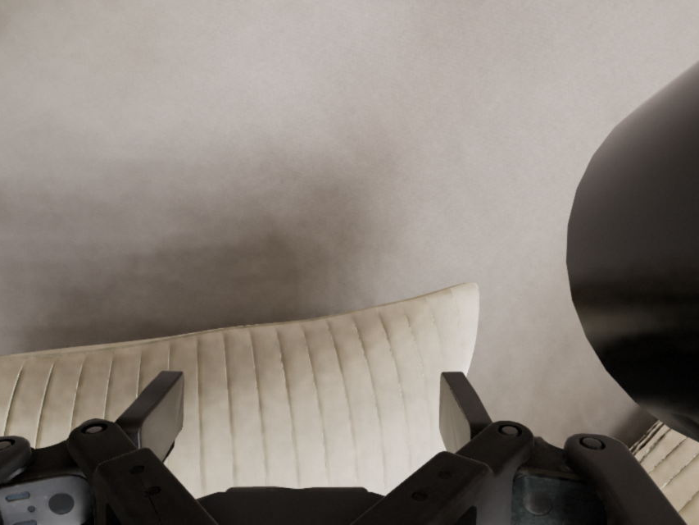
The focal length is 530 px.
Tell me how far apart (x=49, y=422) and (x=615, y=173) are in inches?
9.42

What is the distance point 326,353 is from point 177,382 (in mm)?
89

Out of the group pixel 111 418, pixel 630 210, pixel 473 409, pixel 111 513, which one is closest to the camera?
pixel 630 210

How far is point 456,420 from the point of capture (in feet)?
0.49

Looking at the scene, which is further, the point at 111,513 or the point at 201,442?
the point at 201,442

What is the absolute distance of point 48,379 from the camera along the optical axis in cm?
22.3

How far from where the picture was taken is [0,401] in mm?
212

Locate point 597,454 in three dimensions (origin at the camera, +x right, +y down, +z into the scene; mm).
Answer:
(55, 42, 119)

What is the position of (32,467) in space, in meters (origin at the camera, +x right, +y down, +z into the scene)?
(-0.073, 0.047, 0.121)

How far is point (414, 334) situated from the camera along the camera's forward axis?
0.25 meters

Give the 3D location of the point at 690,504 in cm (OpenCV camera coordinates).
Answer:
(18.5, 13.1, 29.3)

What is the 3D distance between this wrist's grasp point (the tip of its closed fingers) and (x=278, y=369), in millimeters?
52

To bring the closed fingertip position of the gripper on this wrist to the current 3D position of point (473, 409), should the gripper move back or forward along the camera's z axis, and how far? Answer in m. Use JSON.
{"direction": "back", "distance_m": 0.042}

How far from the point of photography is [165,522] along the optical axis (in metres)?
0.09

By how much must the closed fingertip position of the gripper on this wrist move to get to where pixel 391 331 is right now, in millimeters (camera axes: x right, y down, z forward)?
(32, -9, 65)

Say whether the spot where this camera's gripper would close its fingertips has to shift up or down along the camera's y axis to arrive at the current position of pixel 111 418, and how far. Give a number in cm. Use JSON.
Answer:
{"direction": "down", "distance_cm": 2.2}

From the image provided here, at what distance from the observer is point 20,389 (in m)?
0.22

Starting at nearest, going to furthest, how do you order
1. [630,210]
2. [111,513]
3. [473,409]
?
[630,210], [111,513], [473,409]

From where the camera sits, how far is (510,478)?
4.67 inches

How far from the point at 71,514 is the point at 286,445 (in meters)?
0.11

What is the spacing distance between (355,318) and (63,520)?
153mm

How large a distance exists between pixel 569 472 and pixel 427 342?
13.4cm

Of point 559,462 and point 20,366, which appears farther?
point 20,366

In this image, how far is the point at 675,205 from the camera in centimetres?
1.7

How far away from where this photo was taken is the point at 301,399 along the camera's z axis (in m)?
0.23

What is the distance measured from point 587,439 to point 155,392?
115 mm

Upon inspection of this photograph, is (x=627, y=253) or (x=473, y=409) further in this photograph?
(x=473, y=409)
